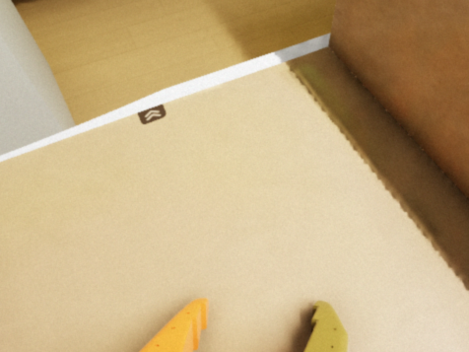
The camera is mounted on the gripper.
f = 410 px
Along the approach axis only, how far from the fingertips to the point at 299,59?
4.4in
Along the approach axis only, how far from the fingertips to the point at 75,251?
0.7in
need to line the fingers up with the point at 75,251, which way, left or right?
left
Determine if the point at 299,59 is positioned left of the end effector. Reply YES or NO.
NO
